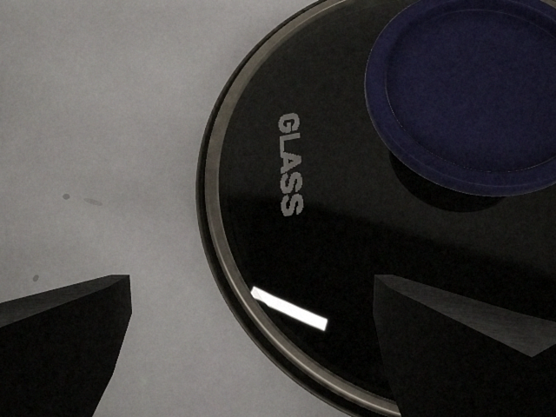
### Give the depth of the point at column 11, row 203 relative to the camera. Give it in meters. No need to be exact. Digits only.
0.30

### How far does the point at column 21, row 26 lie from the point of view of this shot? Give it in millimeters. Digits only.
344

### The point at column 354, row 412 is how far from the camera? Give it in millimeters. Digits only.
169

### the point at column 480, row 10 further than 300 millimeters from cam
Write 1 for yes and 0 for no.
0

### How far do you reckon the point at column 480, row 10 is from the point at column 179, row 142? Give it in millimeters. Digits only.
189

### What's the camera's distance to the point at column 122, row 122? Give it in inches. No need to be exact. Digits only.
12

